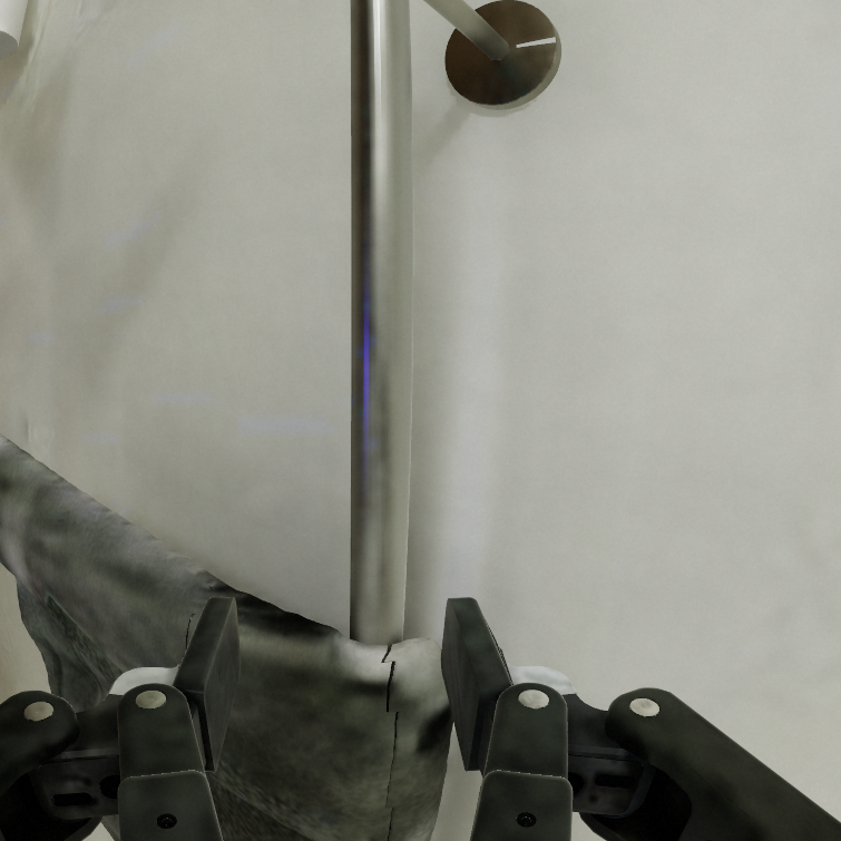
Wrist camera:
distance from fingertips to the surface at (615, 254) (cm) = 17.6
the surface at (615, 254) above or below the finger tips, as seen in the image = above
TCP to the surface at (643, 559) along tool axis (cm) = 7.7
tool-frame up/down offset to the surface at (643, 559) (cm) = 2.2 down
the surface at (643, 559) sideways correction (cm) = 12.3 right
